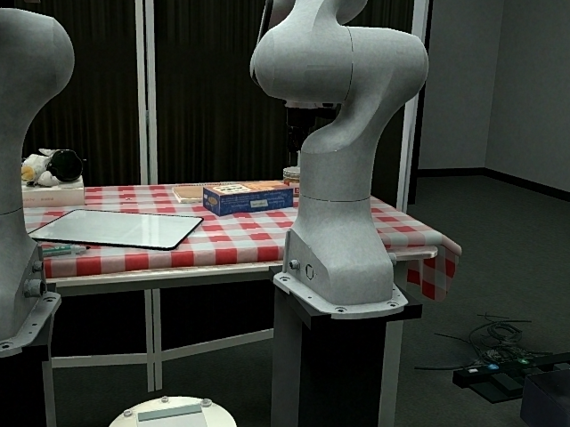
Query: Tell which is farther away: the white box located at <80, 198> or the green marker located at <45, 251>.
Result: white box
Query: How far do you reckon the white box located at <80, 198> is from the green marker located at <45, 251> in centimetres? Number only.
Result: 38.1
Query: So how far away from us is the whiteboard located at <118, 231> in this picture in centimetres? Number only.
Result: 118.4
Query: Is the point at <130, 250> farther from the camera than the brown spiral notebook located at <194, 191>, or is it the other way around?
Result: brown spiral notebook located at <194, 191>
Query: From where the camera is, is the point at <184, 232> the more distant one compared to the point at <289, 182>? (yes/no)
Result: no
